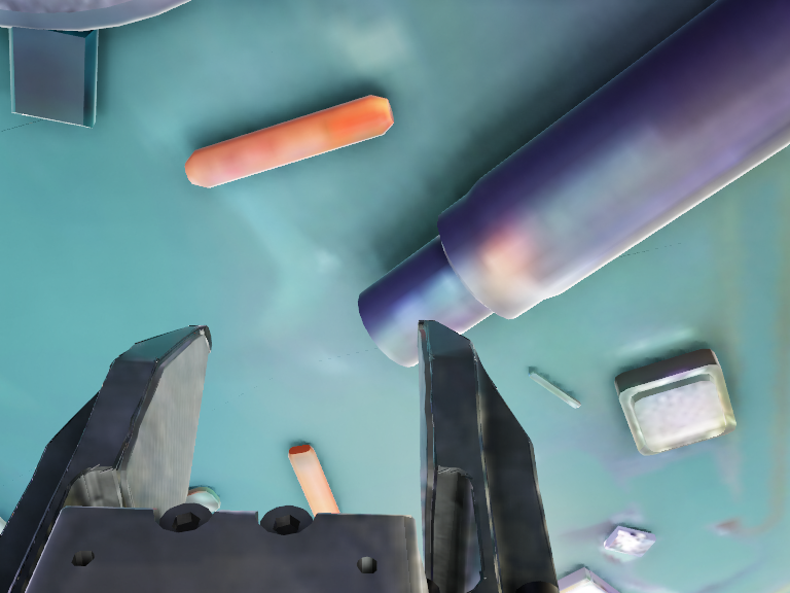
longest dimension the orange rod at (293, 135)
(a) 48mm
(b) 76mm
a
Could a parallel gripper set to 56mm close around the small rounded square block?
(a) No
(b) Yes
b
Quick check: how far is the small rounded square block at (680, 393) from the orange rod at (293, 135)?
(a) 60mm
(b) 127mm
(c) 266mm
b
